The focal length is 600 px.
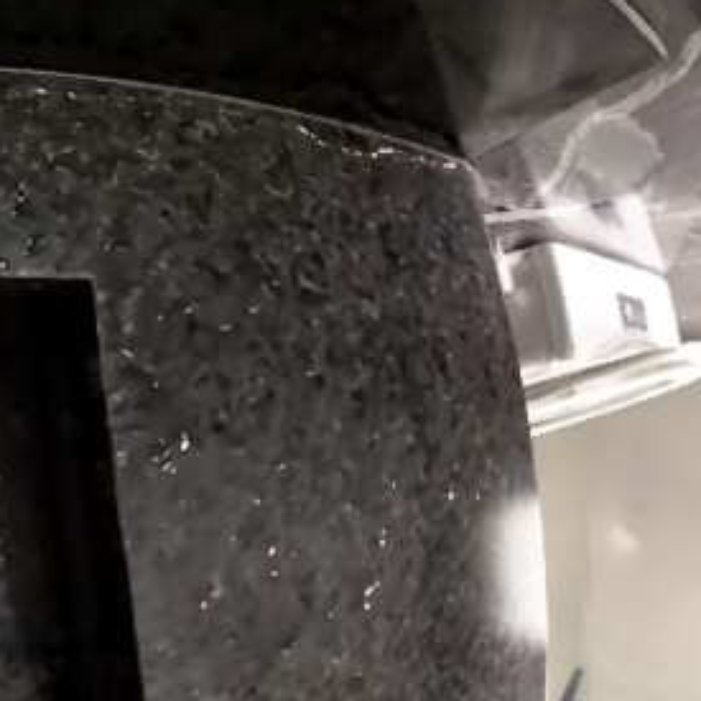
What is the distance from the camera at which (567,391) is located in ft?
1.939

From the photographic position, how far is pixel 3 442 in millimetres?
257

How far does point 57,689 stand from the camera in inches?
9.50

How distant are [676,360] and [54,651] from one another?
602 millimetres

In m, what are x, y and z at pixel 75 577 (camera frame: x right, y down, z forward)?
(-0.121, 0.102, 0.236)

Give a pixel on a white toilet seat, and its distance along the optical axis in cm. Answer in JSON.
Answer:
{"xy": [628, 383], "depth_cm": 56.7}

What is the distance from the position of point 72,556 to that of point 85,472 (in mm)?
54

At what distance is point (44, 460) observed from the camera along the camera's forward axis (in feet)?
0.897

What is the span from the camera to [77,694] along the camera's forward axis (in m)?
0.250

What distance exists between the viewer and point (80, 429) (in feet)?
0.717

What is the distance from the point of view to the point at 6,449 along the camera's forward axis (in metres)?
0.257

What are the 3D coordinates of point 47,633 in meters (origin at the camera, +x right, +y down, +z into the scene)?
(-0.144, 0.141, 0.246)

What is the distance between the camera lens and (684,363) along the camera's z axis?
22.68 inches
